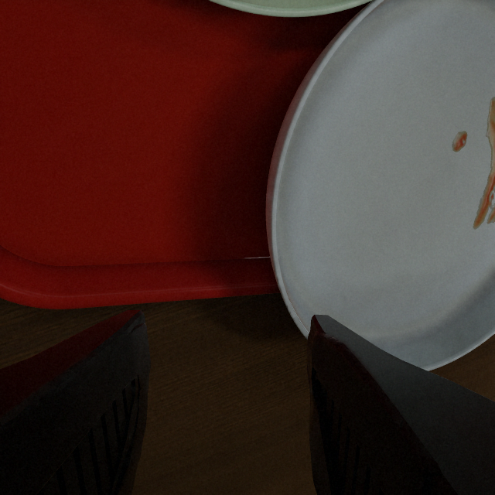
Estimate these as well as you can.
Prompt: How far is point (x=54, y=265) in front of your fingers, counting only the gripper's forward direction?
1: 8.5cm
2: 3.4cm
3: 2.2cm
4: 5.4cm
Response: 1

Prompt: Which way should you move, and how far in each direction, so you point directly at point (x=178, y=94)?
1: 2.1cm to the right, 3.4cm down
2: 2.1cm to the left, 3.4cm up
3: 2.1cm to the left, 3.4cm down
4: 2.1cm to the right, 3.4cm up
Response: 2

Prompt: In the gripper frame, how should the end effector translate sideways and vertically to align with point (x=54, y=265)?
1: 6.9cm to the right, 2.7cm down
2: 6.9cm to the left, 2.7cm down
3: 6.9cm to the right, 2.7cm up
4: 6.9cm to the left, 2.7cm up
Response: 2

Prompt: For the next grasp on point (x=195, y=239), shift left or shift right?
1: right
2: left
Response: 2

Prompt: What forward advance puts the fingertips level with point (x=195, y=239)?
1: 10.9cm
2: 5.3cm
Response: 1

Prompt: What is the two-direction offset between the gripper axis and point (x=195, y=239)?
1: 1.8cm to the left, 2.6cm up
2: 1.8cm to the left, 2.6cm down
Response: 2

